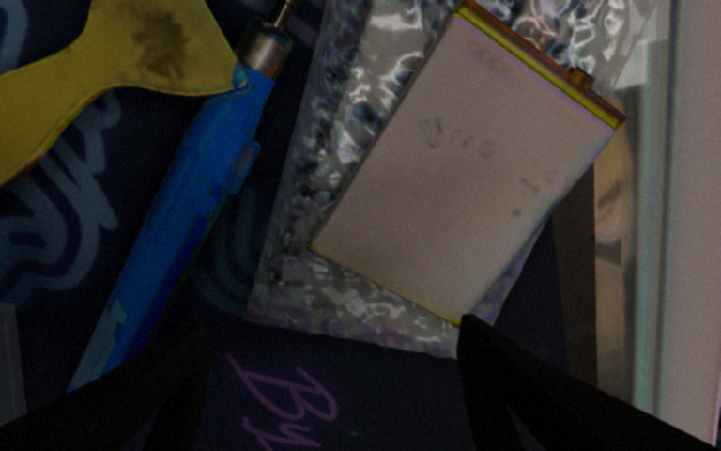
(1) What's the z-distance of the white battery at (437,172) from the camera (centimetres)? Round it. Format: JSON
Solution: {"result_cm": 14}
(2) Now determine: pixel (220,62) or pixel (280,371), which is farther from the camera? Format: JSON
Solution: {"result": "pixel (280,371)"}
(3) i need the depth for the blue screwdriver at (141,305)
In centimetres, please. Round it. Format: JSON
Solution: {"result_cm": 14}
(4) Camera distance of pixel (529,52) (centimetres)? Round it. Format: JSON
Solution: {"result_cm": 13}
